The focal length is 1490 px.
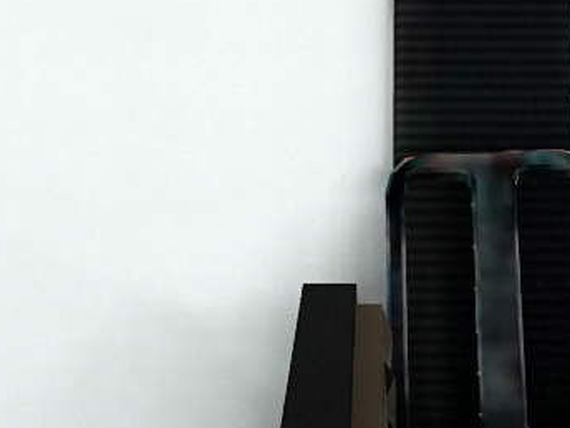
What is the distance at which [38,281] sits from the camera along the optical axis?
139 mm

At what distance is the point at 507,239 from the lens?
0.128 metres

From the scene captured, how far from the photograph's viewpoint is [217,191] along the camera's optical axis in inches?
5.49

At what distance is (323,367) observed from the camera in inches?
4.23

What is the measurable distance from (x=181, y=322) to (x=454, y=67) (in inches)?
1.36

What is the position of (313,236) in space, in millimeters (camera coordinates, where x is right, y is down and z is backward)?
(3, 2, -138)

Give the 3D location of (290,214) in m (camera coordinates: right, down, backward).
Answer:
(0.001, 0.000, -0.138)

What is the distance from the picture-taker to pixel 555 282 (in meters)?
0.133

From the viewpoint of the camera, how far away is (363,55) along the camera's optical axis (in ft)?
0.463

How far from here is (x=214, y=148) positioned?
0.140m

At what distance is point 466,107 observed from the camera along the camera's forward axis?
0.137m

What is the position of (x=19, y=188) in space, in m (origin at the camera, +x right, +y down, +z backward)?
(-0.025, -0.002, -0.141)

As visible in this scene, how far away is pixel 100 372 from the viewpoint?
0.137m

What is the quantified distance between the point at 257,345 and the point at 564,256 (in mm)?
29
